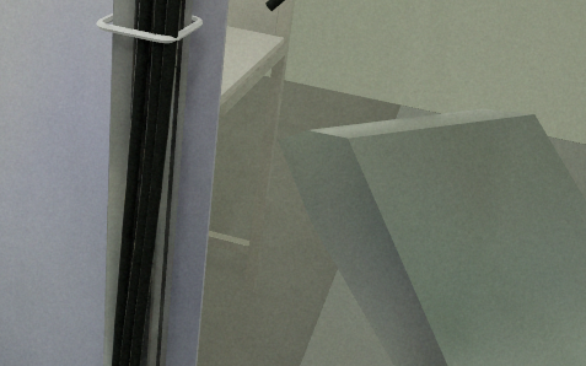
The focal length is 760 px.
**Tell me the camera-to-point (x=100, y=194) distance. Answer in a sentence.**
From the lens, point (x=100, y=194) is about 46.5 centimeters away.

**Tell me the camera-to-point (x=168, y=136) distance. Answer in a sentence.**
From the lens, point (x=168, y=136) is about 39.4 centimeters away.

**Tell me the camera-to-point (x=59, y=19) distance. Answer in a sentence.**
From the lens, point (x=59, y=19) is about 42.4 centimeters away.

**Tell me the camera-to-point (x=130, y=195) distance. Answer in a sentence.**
From the lens, point (x=130, y=195) is about 39.7 centimeters away.

